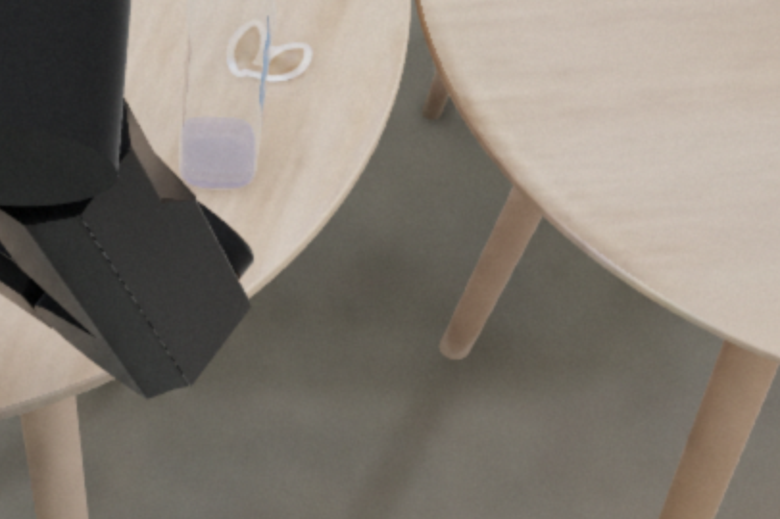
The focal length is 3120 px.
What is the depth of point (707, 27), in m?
2.348
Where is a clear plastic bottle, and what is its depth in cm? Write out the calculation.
Pixel: (208, 106)
Endpoints: (186, 58), (268, 63)
Apparent size = √((268 - 186)² + (63 - 58)²) = 82 px
Physical size ≈ 5.6 cm
Depth = focal length · physical size / apparent size = 3120 · 5.6 / 82 = 213.1 cm
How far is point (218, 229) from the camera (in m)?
1.843
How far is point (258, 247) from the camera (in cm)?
217.4
